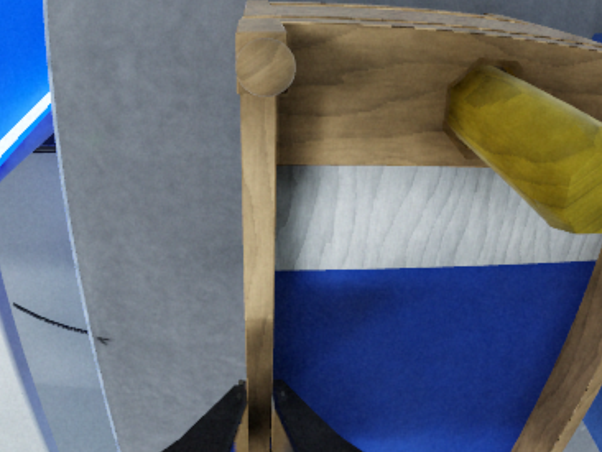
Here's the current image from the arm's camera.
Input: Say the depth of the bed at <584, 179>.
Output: About 2.5 in
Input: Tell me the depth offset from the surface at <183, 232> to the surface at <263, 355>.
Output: About -4.6 in
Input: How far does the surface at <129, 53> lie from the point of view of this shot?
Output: About 7.2 in
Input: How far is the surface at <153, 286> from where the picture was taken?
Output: About 9.4 in
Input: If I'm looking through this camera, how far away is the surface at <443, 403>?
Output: About 5.8 in
